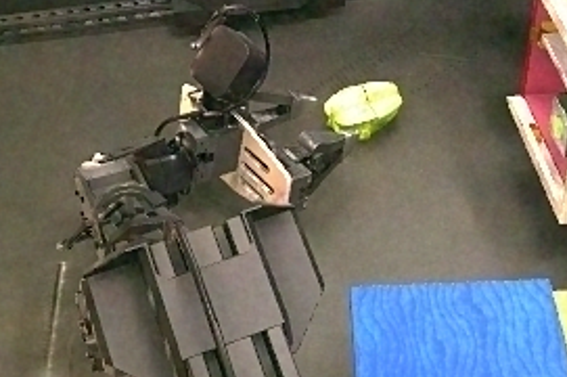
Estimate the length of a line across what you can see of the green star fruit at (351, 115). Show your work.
Real size ≈ 3.9 cm
Edge pixels: (330, 125), (370, 107)
Size in pixels = sqrt((370 - 330)^2 + (125 - 107)^2) = 44 px
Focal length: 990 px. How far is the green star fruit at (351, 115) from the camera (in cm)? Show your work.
Distance from the camera = focal length * real size / size in pixels = 990 * 3.9 / 44 = 87.8 cm
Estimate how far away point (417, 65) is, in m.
0.996
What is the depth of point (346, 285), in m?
0.778
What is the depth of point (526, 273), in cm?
77.6
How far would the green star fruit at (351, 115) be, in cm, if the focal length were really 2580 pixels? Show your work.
Distance from the camera = focal length * real size / size in pixels = 2580 * 3.9 / 44 = 228.7 cm
